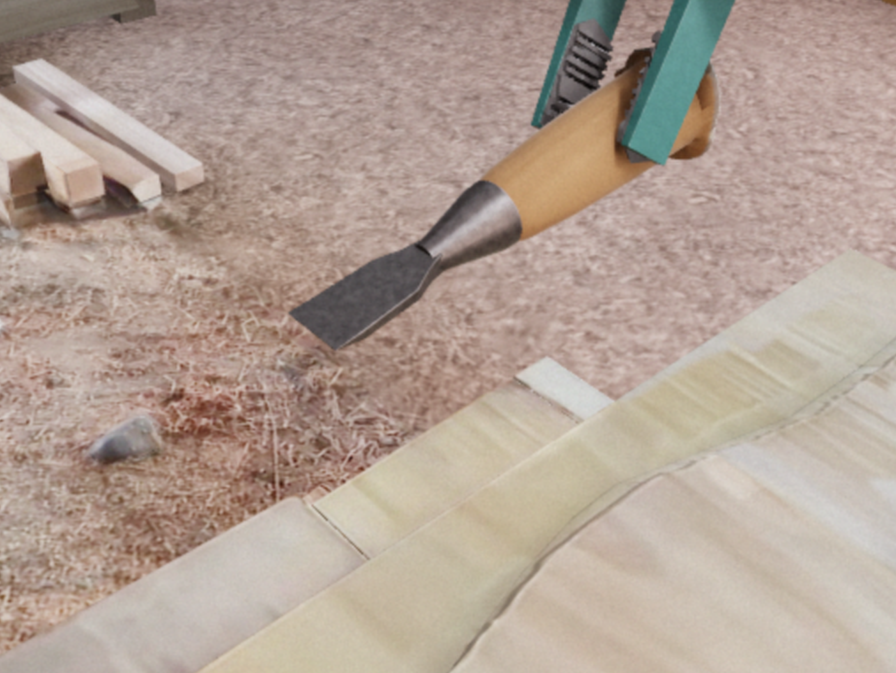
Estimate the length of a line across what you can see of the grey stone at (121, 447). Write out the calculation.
Real size ≈ 8.5 cm
Edge pixels: (98, 462), (153, 428)
Size in the image = √((153 - 98)² + (462 - 428)²) = 65 px
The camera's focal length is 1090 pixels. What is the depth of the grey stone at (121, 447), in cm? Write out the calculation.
Depth = focal length · real size / size in the image = 1090 · 8.5 / 65 = 142.5 cm
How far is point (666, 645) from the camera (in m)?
0.35
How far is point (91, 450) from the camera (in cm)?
147.3
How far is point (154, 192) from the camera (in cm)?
204.1
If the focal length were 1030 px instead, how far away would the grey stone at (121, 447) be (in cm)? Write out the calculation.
Depth = focal length · real size / size in the image = 1030 · 8.5 / 65 = 134.7 cm
